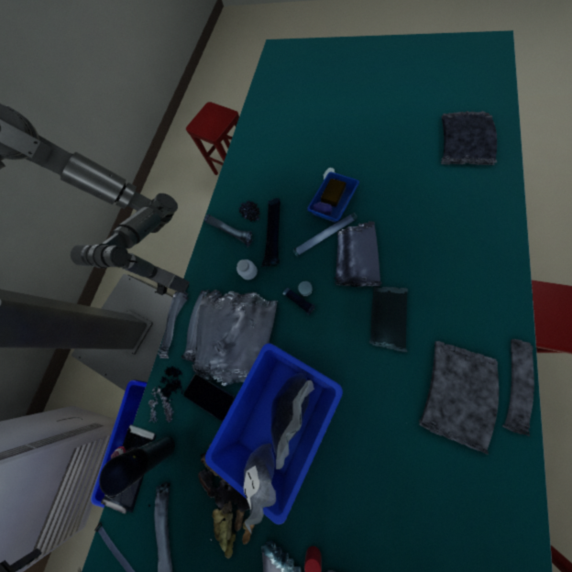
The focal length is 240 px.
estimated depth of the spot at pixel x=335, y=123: 106.6 centimeters
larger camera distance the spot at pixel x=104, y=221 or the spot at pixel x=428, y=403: the spot at pixel x=104, y=221
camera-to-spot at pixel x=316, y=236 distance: 93.5 centimeters
